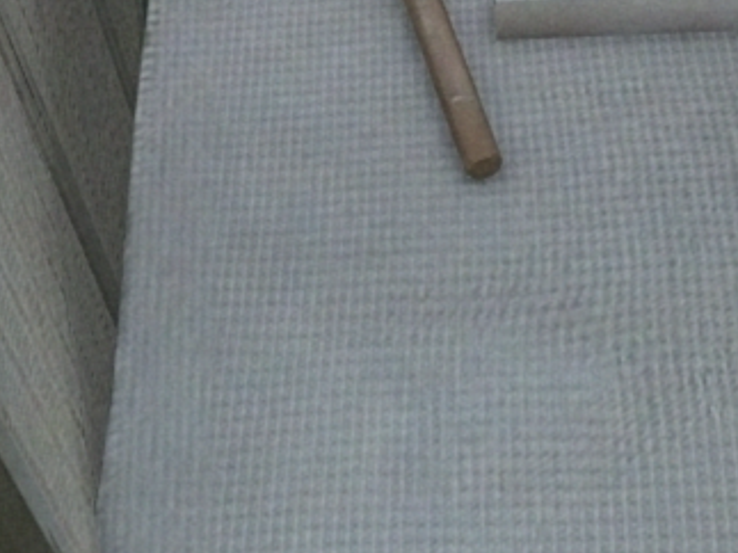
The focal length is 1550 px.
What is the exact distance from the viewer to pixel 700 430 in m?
0.972

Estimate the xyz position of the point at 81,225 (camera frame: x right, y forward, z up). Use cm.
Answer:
(-23.9, 127.2, 4.3)

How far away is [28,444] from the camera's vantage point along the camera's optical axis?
0.807m

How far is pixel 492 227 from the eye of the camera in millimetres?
1072

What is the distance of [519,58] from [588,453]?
0.325 metres

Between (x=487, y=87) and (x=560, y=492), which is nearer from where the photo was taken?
(x=560, y=492)

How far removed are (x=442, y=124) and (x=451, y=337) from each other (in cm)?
17.9

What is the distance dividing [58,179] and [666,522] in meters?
0.543

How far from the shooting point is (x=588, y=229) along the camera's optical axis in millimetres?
1063

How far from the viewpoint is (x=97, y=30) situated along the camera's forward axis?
1695 mm

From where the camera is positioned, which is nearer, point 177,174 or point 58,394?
point 58,394

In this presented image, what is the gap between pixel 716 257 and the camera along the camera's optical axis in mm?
1041

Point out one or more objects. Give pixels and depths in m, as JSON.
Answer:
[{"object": "brown rolling pin", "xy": [478, 140], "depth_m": 1.081}]

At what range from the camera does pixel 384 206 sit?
109.0 centimetres

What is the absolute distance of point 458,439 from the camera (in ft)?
3.226

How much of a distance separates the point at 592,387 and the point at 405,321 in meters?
0.129

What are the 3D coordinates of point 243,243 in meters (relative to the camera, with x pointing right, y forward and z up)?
(-0.088, 1.085, 0.023)

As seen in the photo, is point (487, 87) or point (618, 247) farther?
point (487, 87)
